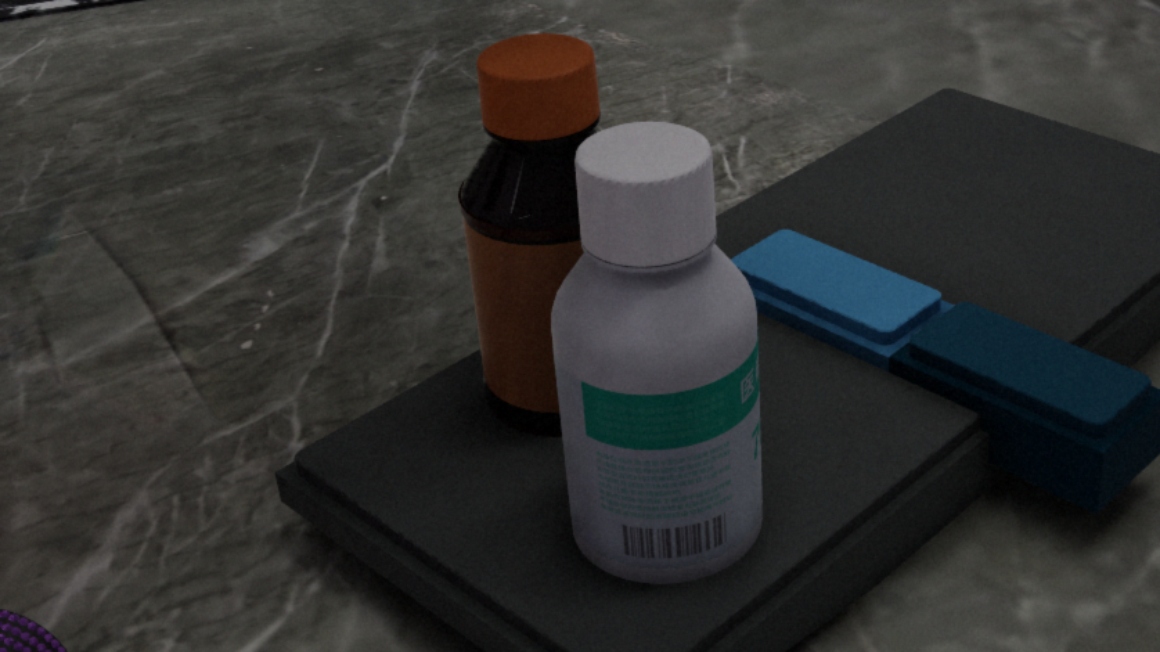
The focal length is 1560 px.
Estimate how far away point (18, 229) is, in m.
0.552
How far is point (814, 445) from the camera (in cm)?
38.9
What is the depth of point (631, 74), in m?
0.647
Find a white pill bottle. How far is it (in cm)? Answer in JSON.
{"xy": [636, 460], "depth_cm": 33.1}
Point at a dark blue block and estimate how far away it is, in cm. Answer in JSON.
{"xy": [1047, 407], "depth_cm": 38.4}
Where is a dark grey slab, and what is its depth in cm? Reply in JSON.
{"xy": [489, 510], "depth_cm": 37.2}
